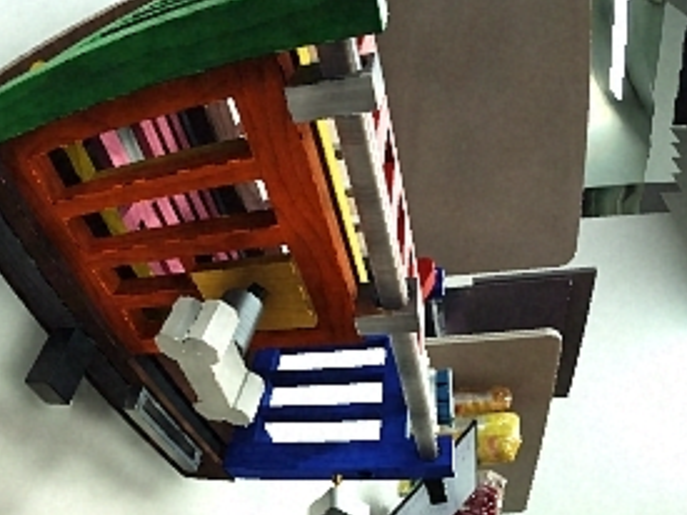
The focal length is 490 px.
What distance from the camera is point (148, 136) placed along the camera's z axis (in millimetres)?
201

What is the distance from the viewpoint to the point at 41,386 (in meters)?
0.134

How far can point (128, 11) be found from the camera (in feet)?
0.547

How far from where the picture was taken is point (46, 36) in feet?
0.519

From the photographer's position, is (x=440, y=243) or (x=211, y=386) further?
(x=440, y=243)

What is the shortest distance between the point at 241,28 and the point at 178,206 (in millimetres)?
153

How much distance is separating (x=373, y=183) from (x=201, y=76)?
0.142 ft

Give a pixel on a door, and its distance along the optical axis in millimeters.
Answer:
(301, 313), 131 millimeters

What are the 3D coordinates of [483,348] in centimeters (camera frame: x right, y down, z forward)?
(28.7, 18.7, 97.4)

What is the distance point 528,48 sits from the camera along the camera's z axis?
552 millimetres

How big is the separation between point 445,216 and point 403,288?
2.122 ft

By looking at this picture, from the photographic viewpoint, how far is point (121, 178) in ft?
0.382

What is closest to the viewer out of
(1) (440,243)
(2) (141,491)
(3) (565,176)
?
(2) (141,491)

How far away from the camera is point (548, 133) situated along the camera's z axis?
630 mm

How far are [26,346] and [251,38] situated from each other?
0.131 metres

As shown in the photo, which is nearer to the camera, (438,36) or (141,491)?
(141,491)

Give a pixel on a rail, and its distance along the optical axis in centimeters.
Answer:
(393, 288), 12.6 centimeters

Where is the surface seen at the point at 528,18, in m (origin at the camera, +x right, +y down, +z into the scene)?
(0.220, -0.295, 0.525)

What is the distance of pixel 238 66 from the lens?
9.1 cm
